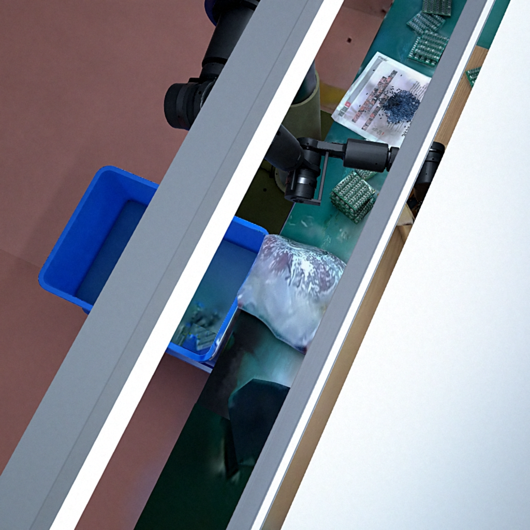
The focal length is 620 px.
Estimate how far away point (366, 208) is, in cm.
178.1
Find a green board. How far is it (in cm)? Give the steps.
Position in the image: (429, 24)
Endpoints: (416, 31), (434, 14)
Size in pixels = √((434 − 416)² + (31 − 14)²) = 25 px
Actual size ≈ 8.0 cm
Distance from the camera = focal length × actual size ÷ size in pixels = 620 × 8.0 ÷ 25 = 198.4 cm
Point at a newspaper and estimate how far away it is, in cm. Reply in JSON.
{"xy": [378, 81], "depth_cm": 190.6}
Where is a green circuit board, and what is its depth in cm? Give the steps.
Position in the image: (429, 47)
Endpoints: (419, 39), (442, 50)
Size in pixels = √((442 − 419)² + (50 − 39)²) = 25 px
Actual size ≈ 8.0 cm
Distance from the camera = focal length × actual size ÷ size in pixels = 620 × 8.0 ÷ 25 = 198.4 cm
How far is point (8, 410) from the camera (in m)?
2.520
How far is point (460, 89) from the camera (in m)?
1.844
